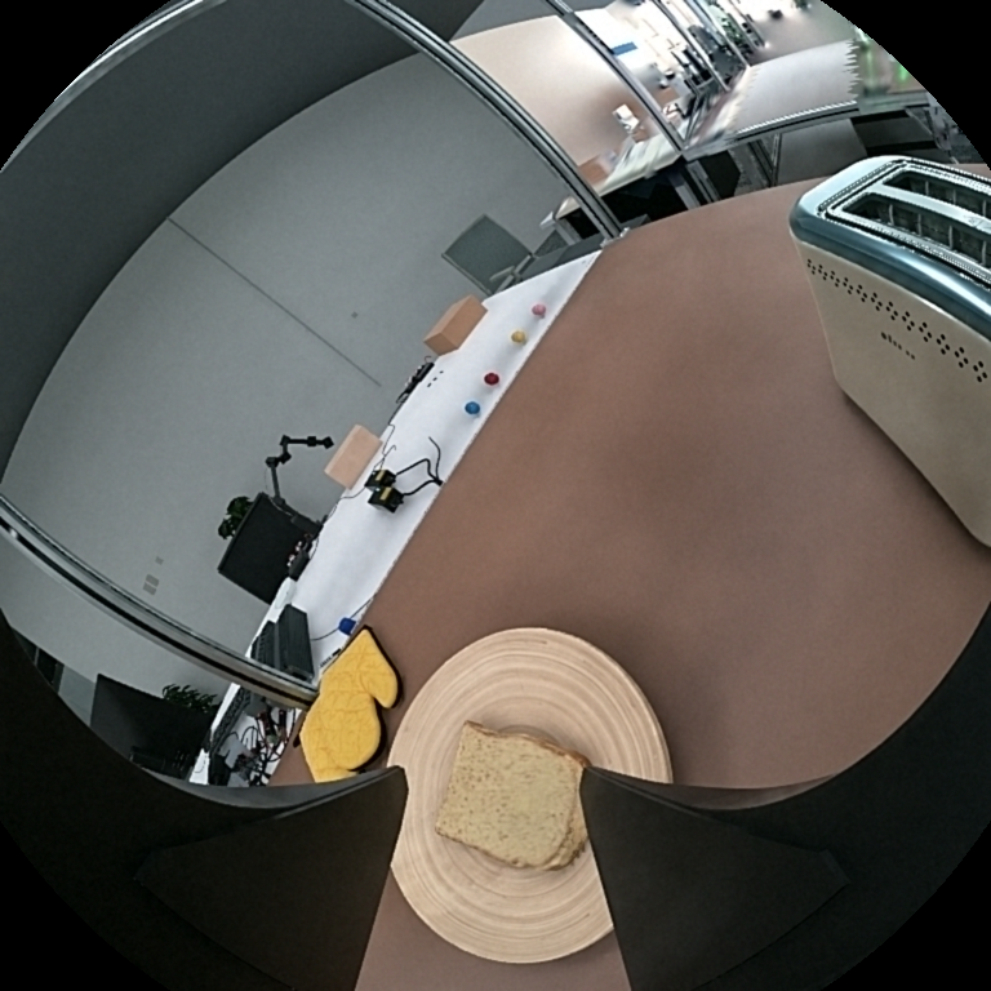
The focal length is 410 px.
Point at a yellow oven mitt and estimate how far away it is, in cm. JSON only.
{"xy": [359, 734], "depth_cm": 44.6}
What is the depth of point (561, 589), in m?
0.402
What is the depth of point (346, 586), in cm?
81.7
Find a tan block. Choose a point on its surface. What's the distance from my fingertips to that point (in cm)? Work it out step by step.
Where the fingertips would meet: at (493, 781), depth ~ 9.4 cm
Tan block: at (360, 438), depth ~ 116.0 cm
Forward = object depth - fingertip depth = 116.0 - 9.4 = 106.6 cm
Right of the fingertips ~ -40.0 cm
Down from the fingertips ~ -24.9 cm
Distance = sqrt(forward**2 + right**2 + down**2) = sqrt(106.6**2 + (-40.0)**2 + (-24.9)**2) = 116.5 cm
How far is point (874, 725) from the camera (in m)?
0.143
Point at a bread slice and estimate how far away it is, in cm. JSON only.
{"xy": [536, 810], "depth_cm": 23.6}
